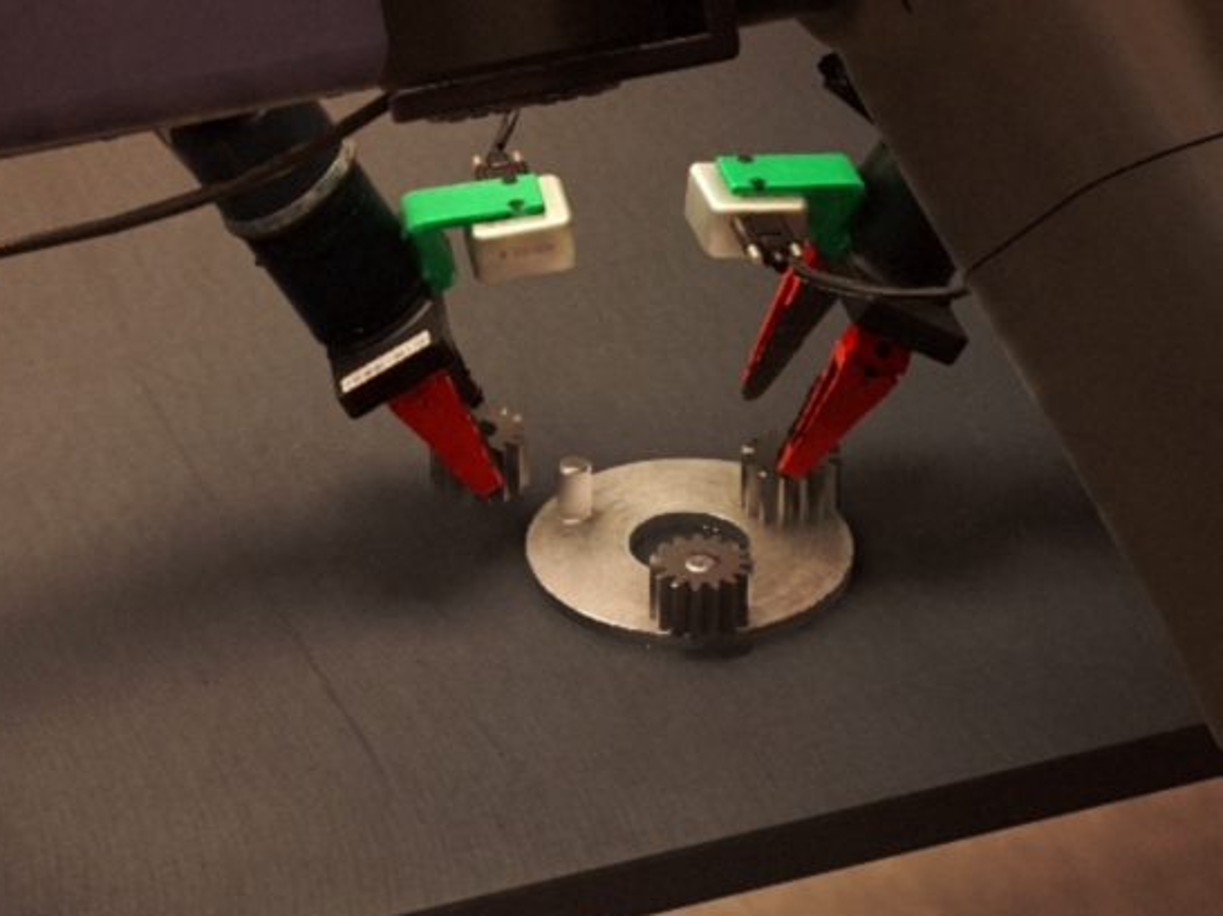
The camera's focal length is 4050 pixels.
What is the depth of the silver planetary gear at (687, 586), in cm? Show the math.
Real size ≈ 4.2 cm
Edge pixels: (649, 586), (752, 586)
Size in the image = 752 - 649 = 103 px
Distance = focal length · real size / size in the image = 4050 · 4.2 / 103 = 165.1 cm
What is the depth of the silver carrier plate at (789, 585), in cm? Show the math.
Real size ≈ 13.7 cm
Edge pixels: (526, 551), (853, 556)
Size in the image = √((853 - 526)² + (556 - 551)²) = 327 px
Distance = focal length · real size / size in the image = 4050 · 13.7 / 327 = 169.7 cm
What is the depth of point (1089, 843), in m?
3.01
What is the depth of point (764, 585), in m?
1.68
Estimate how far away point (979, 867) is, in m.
2.99
